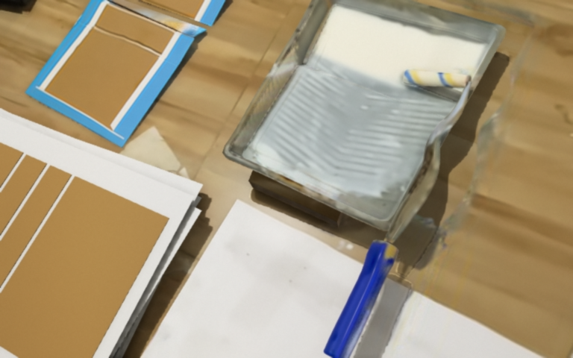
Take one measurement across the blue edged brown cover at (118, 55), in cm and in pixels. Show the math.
Real size: about 24.7 cm
Edge pixels: (73, 119), (152, 9)
Size in the image = sqrt((152 - 73)^2 + (119 - 9)^2) = 135 px
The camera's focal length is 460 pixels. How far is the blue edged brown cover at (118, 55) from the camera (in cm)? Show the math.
Depth = focal length * real size / size in the image = 460 * 24.7 / 135 = 84.2 cm
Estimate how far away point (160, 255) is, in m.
0.621
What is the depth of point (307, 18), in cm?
69.7
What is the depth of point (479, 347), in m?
0.568
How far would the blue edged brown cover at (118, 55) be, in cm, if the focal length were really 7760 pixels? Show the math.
Depth = focal length * real size / size in the image = 7760 * 24.7 / 135 = 1419.8 cm
